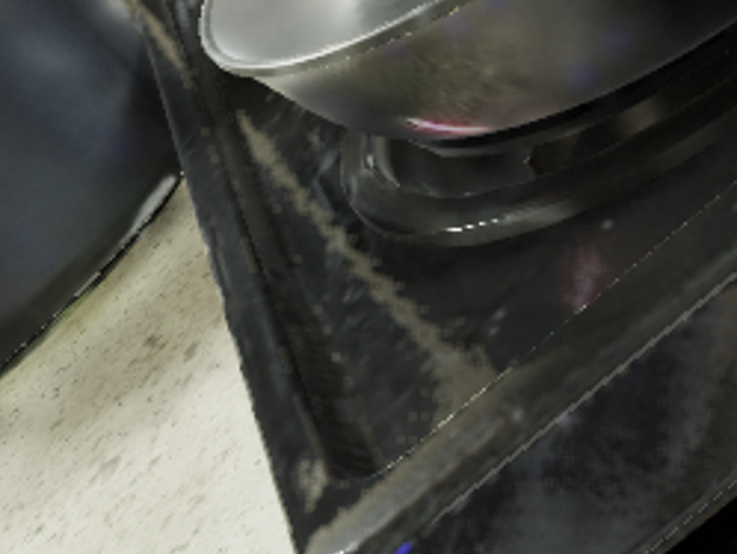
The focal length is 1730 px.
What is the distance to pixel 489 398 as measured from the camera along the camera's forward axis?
1.237 feet

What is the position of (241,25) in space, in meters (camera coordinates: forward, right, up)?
(0.525, -0.039, 0.077)

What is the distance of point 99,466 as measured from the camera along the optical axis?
0.649m

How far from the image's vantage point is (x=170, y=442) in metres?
0.622

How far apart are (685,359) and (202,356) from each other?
32.2cm

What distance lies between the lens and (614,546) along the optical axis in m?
0.377

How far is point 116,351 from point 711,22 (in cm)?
37.6

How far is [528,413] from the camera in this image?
36.5cm

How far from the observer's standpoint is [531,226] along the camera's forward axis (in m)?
0.442

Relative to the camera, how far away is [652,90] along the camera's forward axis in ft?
1.427

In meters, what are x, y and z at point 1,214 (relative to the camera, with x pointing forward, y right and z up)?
(0.755, -0.161, 0.027)

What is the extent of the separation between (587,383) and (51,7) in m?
0.469

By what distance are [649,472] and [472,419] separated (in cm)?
3.9

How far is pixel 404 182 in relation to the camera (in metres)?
0.524

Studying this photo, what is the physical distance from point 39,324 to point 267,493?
0.856 ft

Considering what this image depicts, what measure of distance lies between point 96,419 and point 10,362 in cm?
12.1

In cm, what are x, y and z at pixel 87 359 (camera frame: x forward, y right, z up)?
(73.8, -12.0, -3.6)

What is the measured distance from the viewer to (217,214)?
569 millimetres
